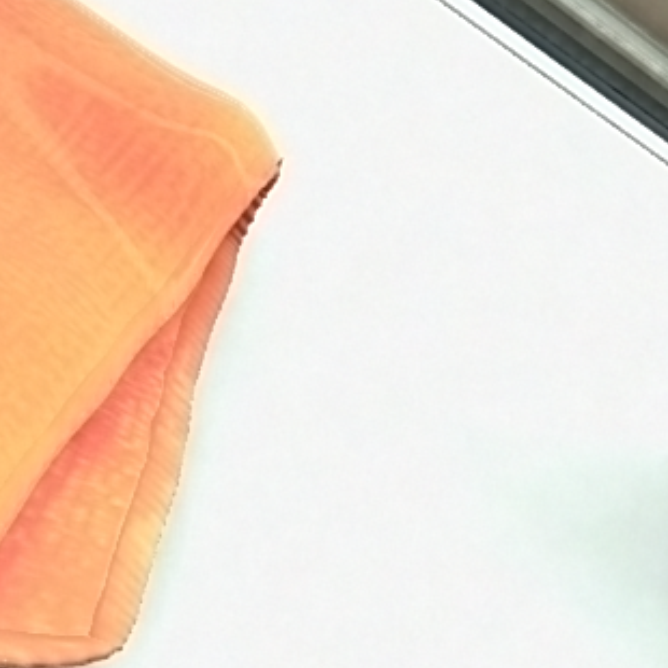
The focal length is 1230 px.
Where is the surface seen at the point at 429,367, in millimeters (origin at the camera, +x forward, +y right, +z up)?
(253, 19, -7)

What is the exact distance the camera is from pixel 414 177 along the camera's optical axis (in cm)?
30.1

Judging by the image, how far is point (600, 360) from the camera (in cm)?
30.1

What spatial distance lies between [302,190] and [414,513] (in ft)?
0.262

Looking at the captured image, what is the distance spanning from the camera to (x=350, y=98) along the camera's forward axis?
30.6 centimetres

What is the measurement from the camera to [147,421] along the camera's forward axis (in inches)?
7.23

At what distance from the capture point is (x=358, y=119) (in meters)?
0.301

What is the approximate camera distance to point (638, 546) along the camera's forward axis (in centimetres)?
26.0

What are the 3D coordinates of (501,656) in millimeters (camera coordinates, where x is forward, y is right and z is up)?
(210, 28, -55)

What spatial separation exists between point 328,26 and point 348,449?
144 mm

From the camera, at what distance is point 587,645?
0.746 ft

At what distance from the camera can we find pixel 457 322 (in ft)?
0.889

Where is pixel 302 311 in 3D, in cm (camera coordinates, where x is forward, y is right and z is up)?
(23.7, -0.6, 0.4)

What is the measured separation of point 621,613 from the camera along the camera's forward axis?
0.241 meters
